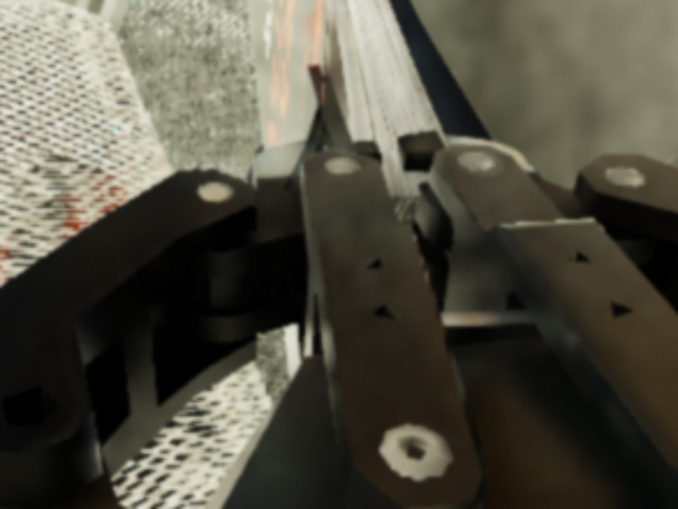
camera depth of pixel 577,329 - 96 millimeters
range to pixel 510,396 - 98 millimeters
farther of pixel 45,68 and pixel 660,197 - pixel 45,68
